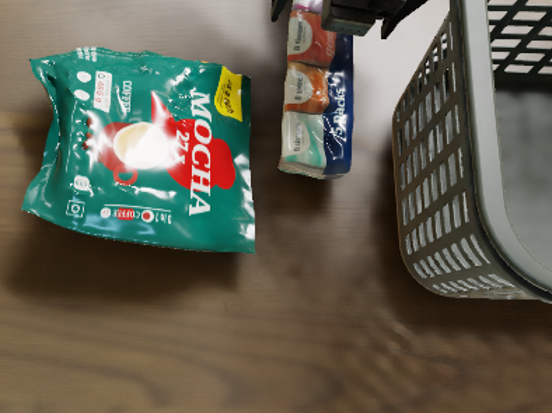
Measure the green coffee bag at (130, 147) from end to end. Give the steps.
Real size ≈ 19.8 cm
Endpoints: (46, 142), (249, 155)
Size in pixels = √((249 − 46)² + (155 − 142)²) = 203 px
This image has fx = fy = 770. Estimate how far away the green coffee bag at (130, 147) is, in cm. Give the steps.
Depth = focal length × real size ÷ size in pixels = 770 × 19.8 ÷ 203 = 75.1 cm
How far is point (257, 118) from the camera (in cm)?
79.6
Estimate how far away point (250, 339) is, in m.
0.744
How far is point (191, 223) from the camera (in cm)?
69.6
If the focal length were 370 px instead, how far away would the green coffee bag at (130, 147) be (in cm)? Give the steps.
Depth = focal length × real size ÷ size in pixels = 370 × 19.8 ÷ 203 = 36.1 cm
